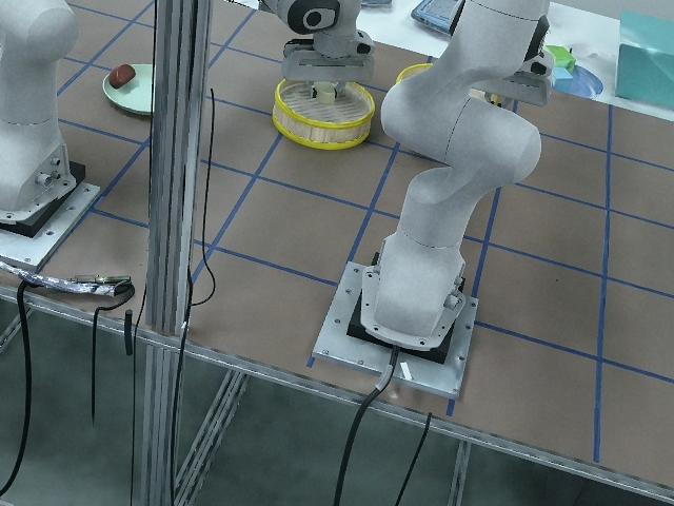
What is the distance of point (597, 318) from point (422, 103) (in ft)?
1.961

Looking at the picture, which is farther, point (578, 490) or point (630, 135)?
point (630, 135)

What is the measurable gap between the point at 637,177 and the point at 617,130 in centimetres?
20.1

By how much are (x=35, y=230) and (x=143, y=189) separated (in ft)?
0.825

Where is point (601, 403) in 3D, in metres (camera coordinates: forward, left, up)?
(1.571, -0.446, -0.253)

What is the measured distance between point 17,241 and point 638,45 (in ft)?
5.681

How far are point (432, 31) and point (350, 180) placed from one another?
0.967 meters

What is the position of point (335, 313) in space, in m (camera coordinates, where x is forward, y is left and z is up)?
(1.612, 0.003, -0.105)

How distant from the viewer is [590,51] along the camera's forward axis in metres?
2.804

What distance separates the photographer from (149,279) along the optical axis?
57.90 inches

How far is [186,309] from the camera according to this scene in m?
1.520

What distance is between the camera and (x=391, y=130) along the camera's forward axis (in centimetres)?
144.7

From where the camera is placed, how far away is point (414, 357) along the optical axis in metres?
1.561

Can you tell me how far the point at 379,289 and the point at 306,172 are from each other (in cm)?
46.8

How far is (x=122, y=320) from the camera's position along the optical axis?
1.559 metres

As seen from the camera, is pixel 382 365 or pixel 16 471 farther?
pixel 16 471

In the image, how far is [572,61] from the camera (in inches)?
96.33

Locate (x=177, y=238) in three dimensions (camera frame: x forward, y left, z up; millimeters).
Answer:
(1414, 242, 22)

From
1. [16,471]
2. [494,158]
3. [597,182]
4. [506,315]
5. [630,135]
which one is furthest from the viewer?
[630,135]

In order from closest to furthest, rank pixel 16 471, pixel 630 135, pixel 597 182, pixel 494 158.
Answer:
1. pixel 494 158
2. pixel 16 471
3. pixel 597 182
4. pixel 630 135

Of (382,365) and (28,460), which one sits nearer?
(382,365)

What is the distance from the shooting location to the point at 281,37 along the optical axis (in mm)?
2380

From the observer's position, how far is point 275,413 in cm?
235.9
